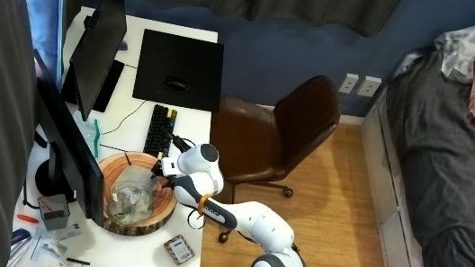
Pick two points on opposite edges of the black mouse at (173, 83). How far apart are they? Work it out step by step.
Real span ≈ 12.0 cm
Endpoints: (163, 80), (188, 87)
Span in pixels = √((188 − 163)² + (87 − 80)²) = 26 px
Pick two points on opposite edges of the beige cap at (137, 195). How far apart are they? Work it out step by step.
Real span ≈ 16.7 cm
Endpoints: (110, 190), (153, 199)
Span in pixels = √((153 − 110)² + (199 − 190)²) = 44 px
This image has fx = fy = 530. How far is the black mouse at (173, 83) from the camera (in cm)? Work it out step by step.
Depth = focal length × real span ÷ span in pixels = 530 × 12.0 ÷ 26 = 244.6 cm
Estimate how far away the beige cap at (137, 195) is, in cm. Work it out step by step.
Depth = focal length × real span ÷ span in pixels = 530 × 16.7 ÷ 44 = 201.2 cm
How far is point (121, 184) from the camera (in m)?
1.997
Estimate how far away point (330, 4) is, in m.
2.611
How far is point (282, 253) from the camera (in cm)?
158.7
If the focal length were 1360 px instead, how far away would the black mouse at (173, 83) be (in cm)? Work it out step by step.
Depth = focal length × real span ÷ span in pixels = 1360 × 12.0 ÷ 26 = 627.7 cm
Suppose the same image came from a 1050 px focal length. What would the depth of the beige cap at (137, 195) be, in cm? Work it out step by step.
Depth = focal length × real span ÷ span in pixels = 1050 × 16.7 ÷ 44 = 398.5 cm
